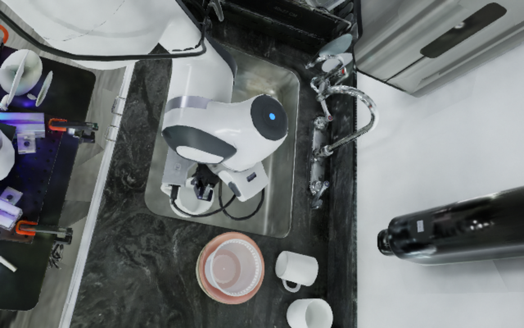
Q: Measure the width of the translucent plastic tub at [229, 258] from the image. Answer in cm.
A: 12 centimeters
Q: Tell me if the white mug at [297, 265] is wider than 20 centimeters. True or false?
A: False
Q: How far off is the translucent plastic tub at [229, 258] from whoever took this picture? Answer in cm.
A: 91 centimeters
